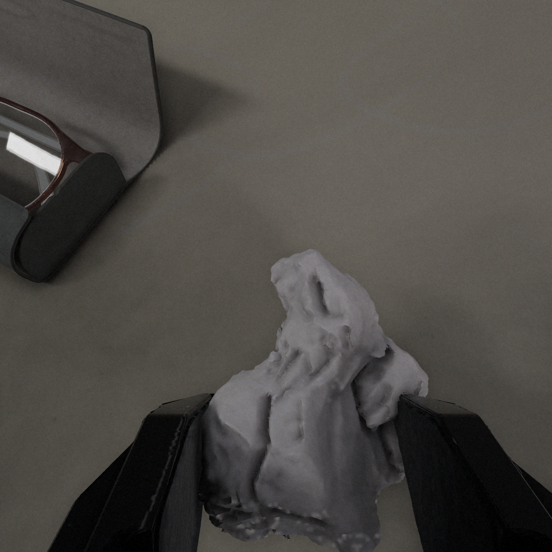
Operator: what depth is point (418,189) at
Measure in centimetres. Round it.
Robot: Approximately 21 centimetres.
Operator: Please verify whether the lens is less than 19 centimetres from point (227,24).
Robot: no
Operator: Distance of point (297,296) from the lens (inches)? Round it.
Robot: Estimated at 4 inches.
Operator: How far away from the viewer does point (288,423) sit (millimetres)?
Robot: Estimated at 86 millimetres.
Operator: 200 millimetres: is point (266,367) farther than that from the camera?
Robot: no
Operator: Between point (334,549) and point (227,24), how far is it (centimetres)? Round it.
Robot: 26 centimetres
